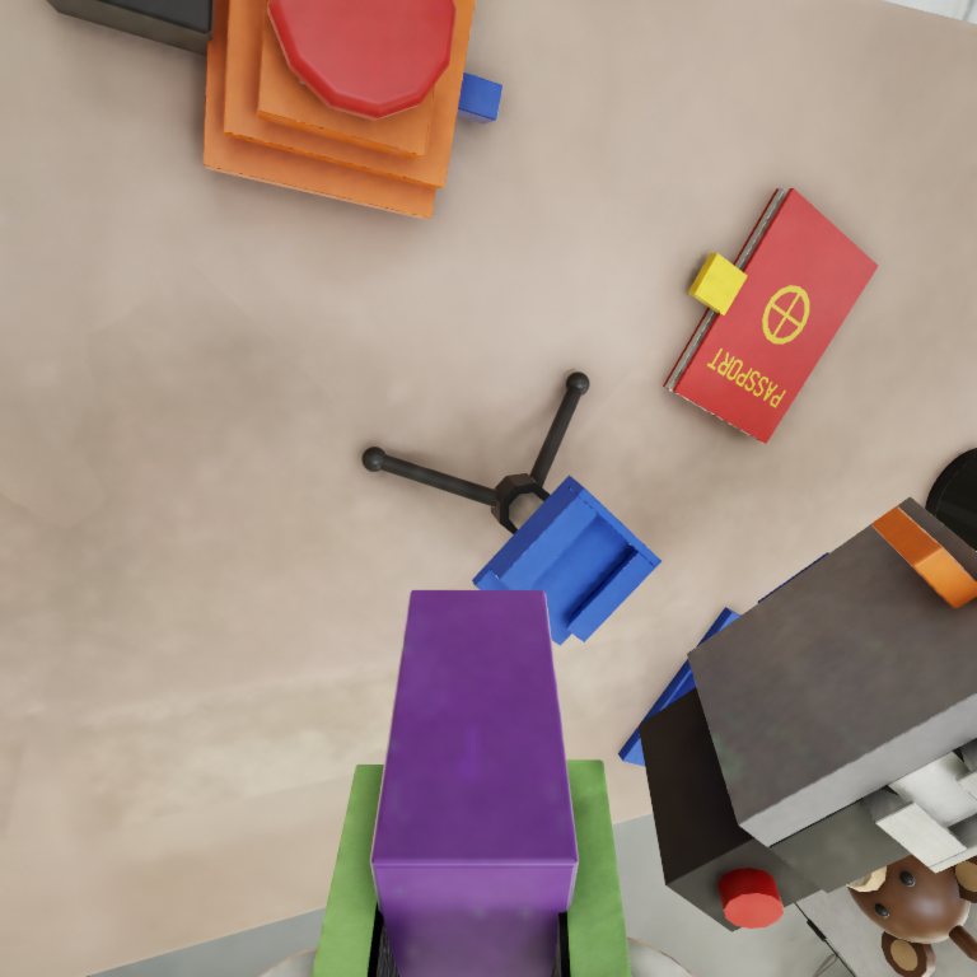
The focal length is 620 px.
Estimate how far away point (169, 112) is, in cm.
24.8
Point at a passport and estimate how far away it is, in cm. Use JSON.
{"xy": [747, 363], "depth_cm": 37.6}
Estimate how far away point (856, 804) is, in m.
0.194
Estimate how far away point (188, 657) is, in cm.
34.5
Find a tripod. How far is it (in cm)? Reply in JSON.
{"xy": [575, 532], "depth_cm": 25.1}
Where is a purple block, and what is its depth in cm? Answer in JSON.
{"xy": [492, 810], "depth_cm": 8.1}
